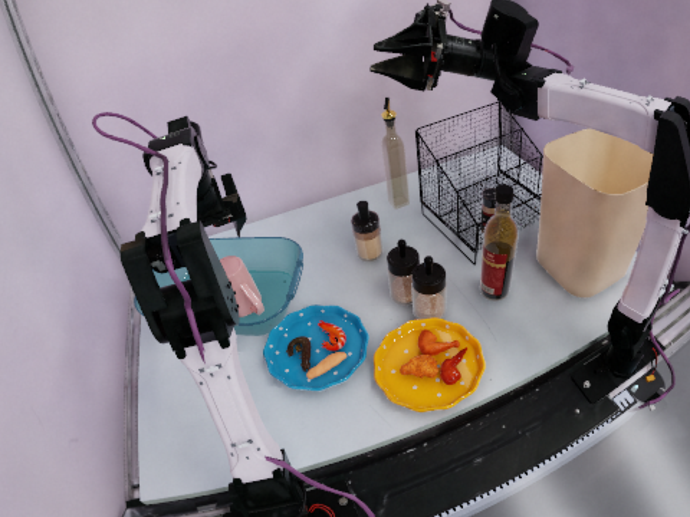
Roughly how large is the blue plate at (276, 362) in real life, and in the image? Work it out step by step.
Actual size ~ 19.6 cm
Opposite edges: (267, 367), (366, 329)
Size in the image = sqrt((366 - 267)**2 + (367 - 329)**2) = 106 px
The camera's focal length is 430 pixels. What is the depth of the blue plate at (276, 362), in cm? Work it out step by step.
Depth = focal length * actual size / size in the image = 430 * 19.6 / 106 = 79.5 cm
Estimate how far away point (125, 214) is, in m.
1.072
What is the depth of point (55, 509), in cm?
42.6
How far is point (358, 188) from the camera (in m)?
1.218
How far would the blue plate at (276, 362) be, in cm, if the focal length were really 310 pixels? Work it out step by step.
Depth = focal length * actual size / size in the image = 310 * 19.6 / 106 = 57.3 cm
